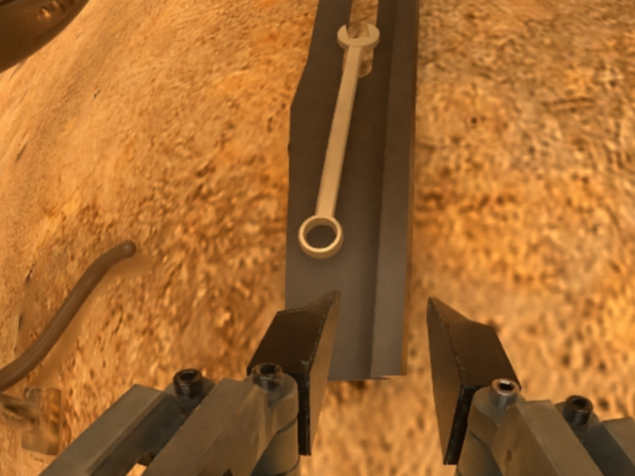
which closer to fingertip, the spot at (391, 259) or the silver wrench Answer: The spot at (391, 259)
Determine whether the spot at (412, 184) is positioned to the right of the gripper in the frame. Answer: Yes
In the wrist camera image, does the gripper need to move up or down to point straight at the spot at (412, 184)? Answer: Up
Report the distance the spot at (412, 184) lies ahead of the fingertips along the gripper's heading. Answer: Approximately 4.5 centimeters
